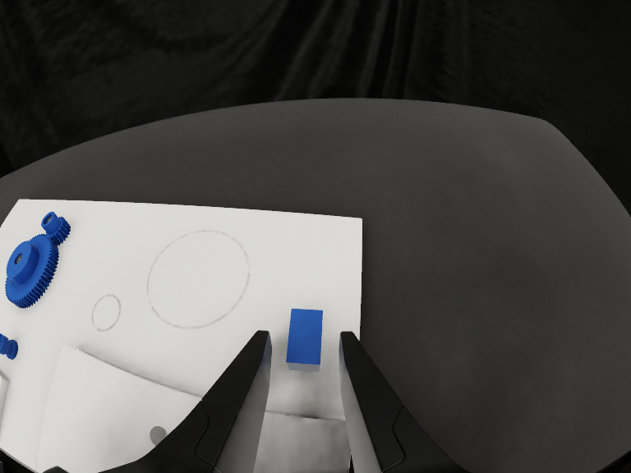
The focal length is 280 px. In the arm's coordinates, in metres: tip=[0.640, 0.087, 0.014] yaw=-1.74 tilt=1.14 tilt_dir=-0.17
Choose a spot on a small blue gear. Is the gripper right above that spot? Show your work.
Small blue gear: pixel (56, 223)
Spot straight below the gripper: (305, 343)
Error right in the picture ≈ -0.194 m
Error up in the picture ≈ 0.068 m
Picture right, in the arm's axes = (cos(yaw), sin(yaw)) = (cos(-1.74), sin(-1.74)) = (-0.168, -0.986)
Picture up, in the arm's axes = (-sin(yaw), cos(yaw)) = (0.986, -0.168)
Move = error right × picture right + error up × picture up = -0.194 × (-0.168, -0.986) + 0.068 × (0.986, -0.168) = (0.100, 0.180) m
Goal = tip + move = (0.640, 0.087) + (0.100, 0.180) = (0.740, 0.267) m
Distance to move = √(0.100² + 0.180²) = 0.206 m
Lined up (within 0.02 m)? 0.206 ≥ 0.02, so no
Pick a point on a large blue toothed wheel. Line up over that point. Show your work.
Large blue toothed wheel: pixel (41, 257)
Spot straight below the gripper: (305, 343)
Error right in the picture ≈ -0.199 m
Error up in the picture ≈ 0.040 m
Picture right, in the arm's axes = (cos(yaw), sin(yaw)) = (cos(-1.74), sin(-1.74)) = (-0.168, -0.986)
Picture up, in the arm's axes = (-sin(yaw), cos(yaw)) = (0.986, -0.168)
Move = error right × picture right + error up × picture up = -0.199 × (-0.168, -0.986) + 0.040 × (0.986, -0.168) = (0.073, 0.189) m
Goal = tip + move = (0.640, 0.087) + (0.073, 0.189) = (0.713, 0.276) m
Distance to move = √(0.073² + 0.189²) = 0.203 m
Lined up before moving (within 0.02 m)? 0.203 ≥ 0.02, so no
